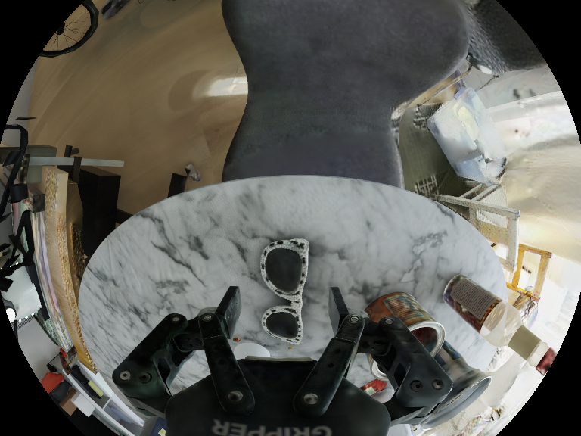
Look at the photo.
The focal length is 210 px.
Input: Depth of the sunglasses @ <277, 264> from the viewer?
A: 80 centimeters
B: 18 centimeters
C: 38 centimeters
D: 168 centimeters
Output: B
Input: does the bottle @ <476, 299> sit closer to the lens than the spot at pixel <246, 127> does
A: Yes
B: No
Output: A
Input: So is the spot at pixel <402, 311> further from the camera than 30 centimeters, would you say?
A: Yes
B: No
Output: B
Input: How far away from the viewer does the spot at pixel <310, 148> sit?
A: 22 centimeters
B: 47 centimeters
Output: B
